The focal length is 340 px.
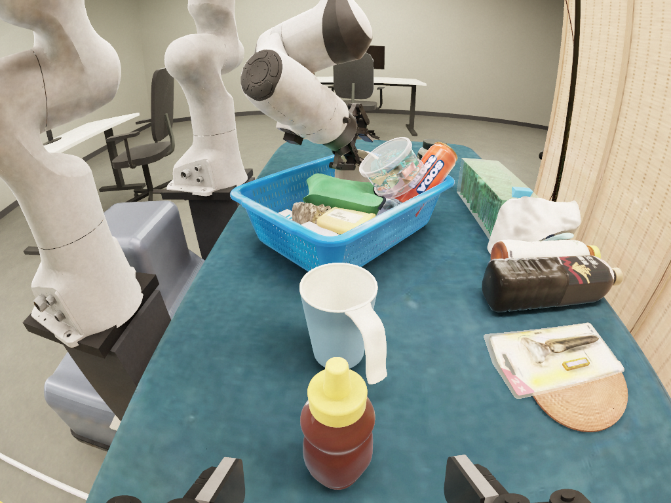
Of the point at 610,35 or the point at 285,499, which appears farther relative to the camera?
the point at 610,35

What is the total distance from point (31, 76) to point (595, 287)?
799 mm

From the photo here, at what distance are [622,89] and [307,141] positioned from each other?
4.114ft

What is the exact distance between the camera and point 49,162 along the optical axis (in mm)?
288

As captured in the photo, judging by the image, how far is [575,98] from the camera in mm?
1192

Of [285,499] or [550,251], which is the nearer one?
[285,499]

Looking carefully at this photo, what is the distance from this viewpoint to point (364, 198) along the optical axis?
55.8 cm

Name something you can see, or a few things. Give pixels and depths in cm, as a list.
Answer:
- light blue cup (350, 306): 40.6 cm
- brown syrup bottle (335, 452): 21.2 cm
- brown round coaster (605, 396): 30.9 cm
- blue basket (373, 231): 50.4 cm
- razor (525, 367): 36.5 cm
- dark bottle (504, 287): 42.3 cm

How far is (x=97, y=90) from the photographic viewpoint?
0.320 meters

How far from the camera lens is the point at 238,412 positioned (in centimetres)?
33.3

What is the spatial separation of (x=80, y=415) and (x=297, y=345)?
0.736 meters

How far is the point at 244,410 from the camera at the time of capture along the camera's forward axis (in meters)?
0.336

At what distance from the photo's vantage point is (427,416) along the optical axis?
328 mm

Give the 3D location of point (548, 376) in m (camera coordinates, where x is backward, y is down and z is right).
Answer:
(-0.348, 0.155, 0.263)

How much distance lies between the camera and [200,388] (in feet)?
1.173

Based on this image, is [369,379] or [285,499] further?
[369,379]

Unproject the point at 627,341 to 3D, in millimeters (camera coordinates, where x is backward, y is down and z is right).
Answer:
(-381, 138, 448)

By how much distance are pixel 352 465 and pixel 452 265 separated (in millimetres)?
402
